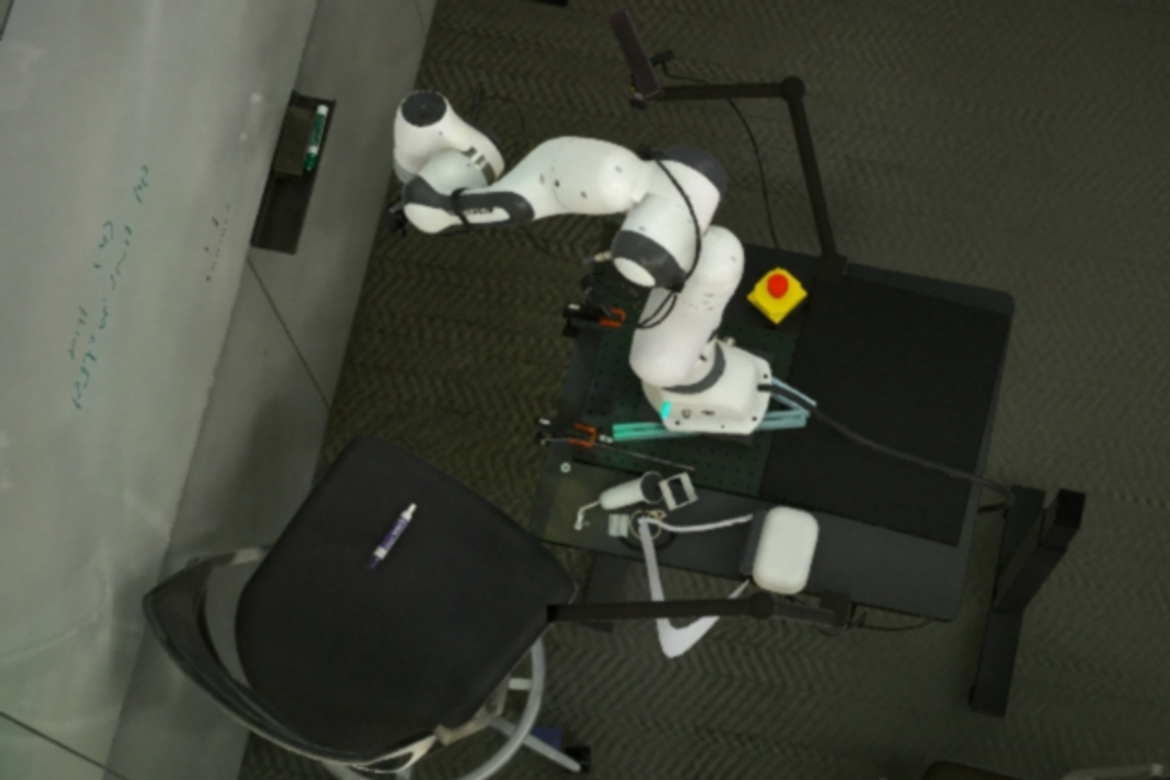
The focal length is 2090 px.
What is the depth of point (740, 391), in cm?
355.3
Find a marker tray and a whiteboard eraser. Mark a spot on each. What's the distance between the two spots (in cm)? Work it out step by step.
Marker tray: at (286, 224), depth ~ 370.3 cm
Whiteboard eraser: at (288, 163), depth ~ 369.5 cm
Offset across the image ~ 10.7 cm
Depth offset = 370.3 - 369.5 = 0.8 cm
Straight-line distance = sqrt(offset across the image**2 + depth offset**2) = sqrt(10.7**2 + 0.8**2) = 10.7 cm
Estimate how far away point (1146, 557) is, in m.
4.45
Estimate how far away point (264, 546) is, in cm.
367.6
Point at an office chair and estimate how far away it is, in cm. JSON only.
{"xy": [432, 609], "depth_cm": 361.7}
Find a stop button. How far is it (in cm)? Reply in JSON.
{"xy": [785, 288], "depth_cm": 362.9}
